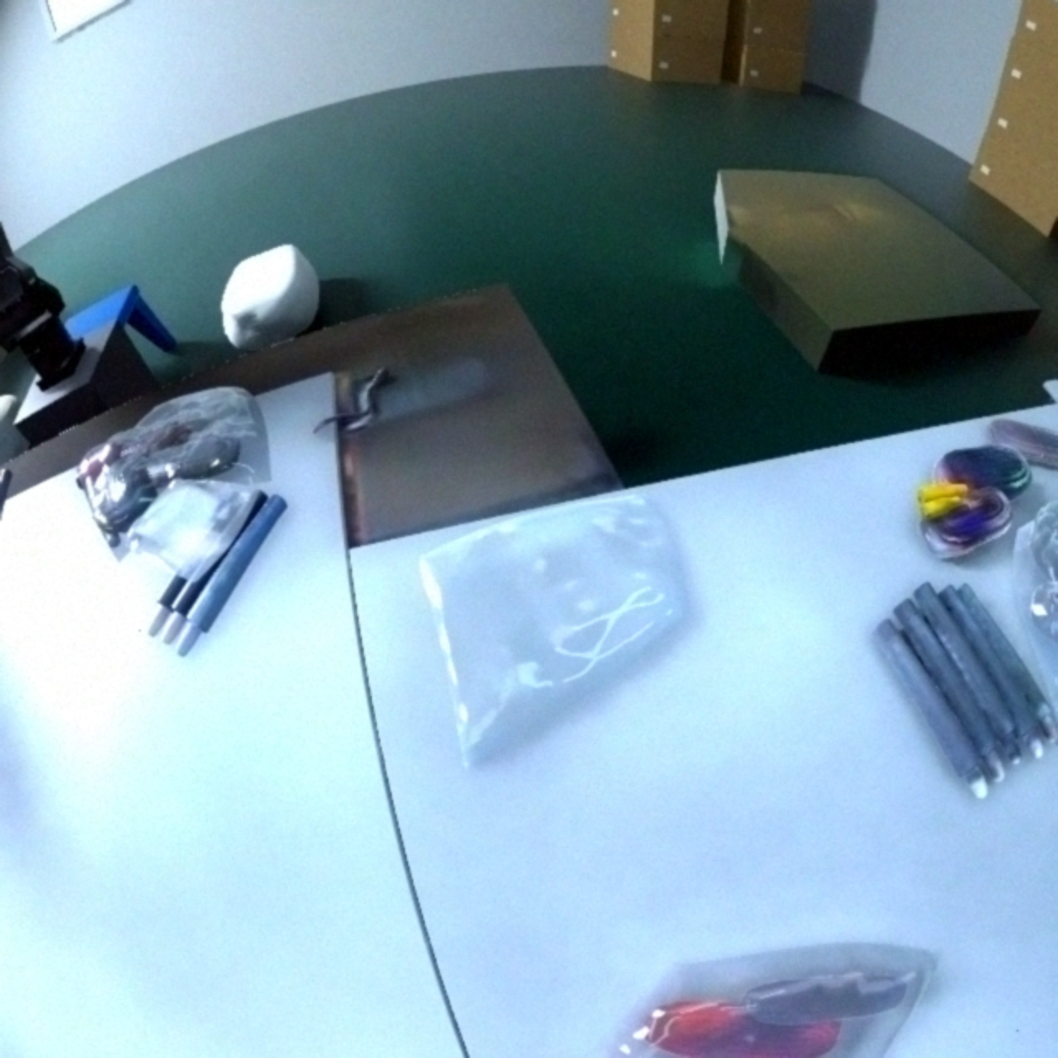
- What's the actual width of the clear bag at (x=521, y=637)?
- About 13.4 centimeters.
